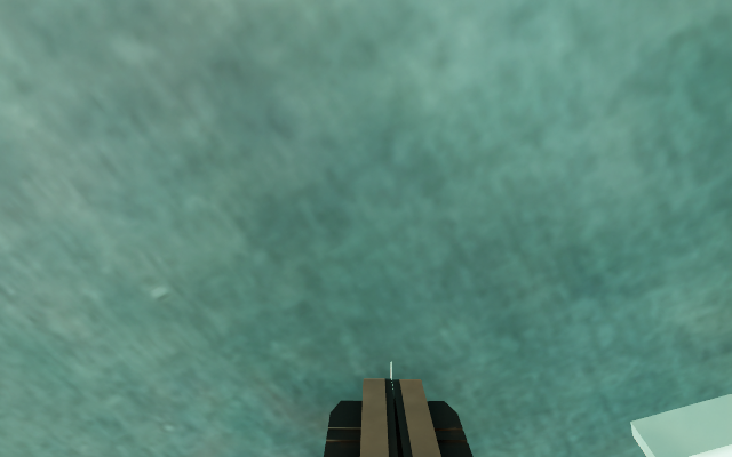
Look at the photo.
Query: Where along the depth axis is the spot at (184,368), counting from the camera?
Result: About 151 millimeters.
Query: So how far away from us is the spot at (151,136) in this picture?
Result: About 119 millimeters.
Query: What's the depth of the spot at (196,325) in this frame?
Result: About 144 millimeters.
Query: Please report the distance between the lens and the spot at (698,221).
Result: About 130 millimeters.
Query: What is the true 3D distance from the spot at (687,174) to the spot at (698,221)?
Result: About 15 millimeters.
